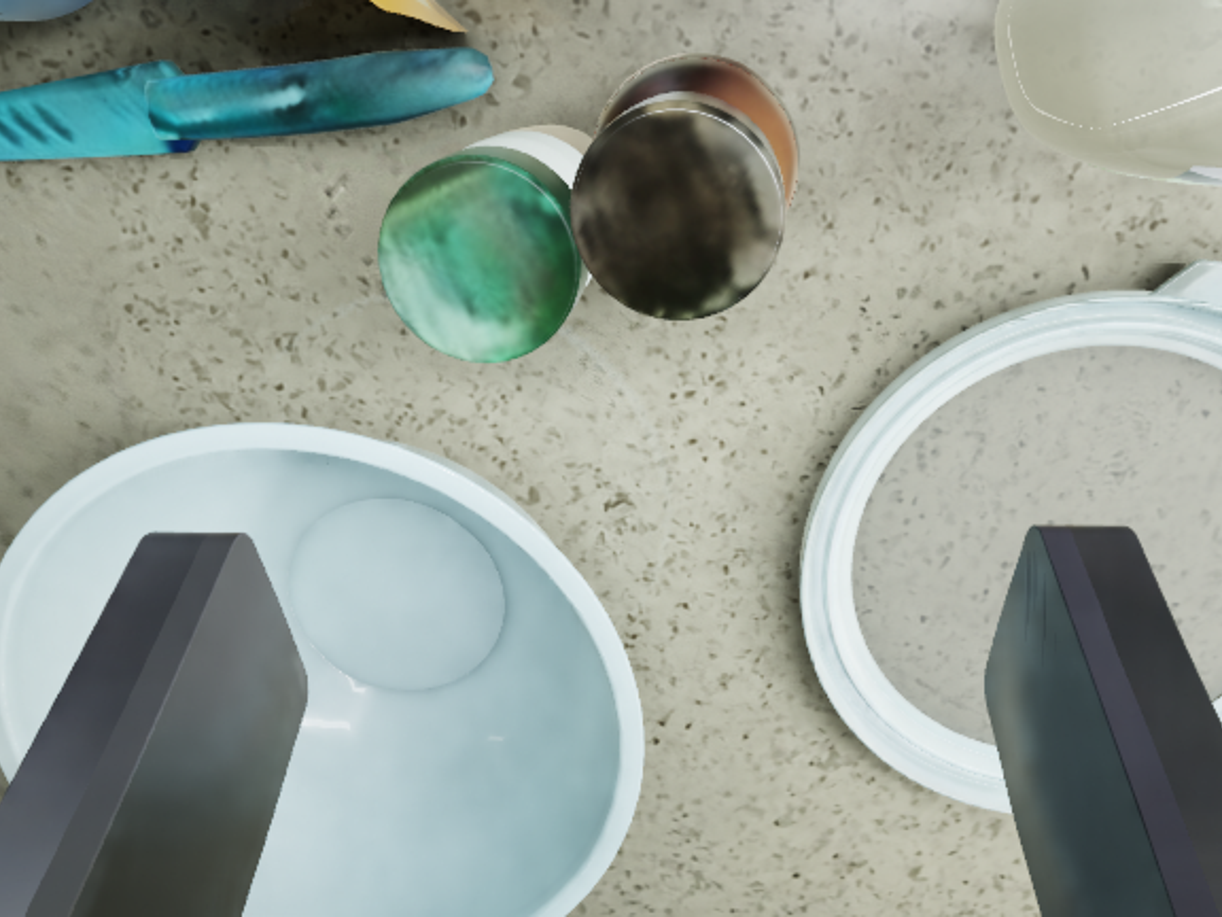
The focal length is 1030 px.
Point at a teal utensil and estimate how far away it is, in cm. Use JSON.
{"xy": [253, 94], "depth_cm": 28.9}
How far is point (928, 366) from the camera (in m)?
0.306
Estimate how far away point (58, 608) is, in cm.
29.3
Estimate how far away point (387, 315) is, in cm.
32.4
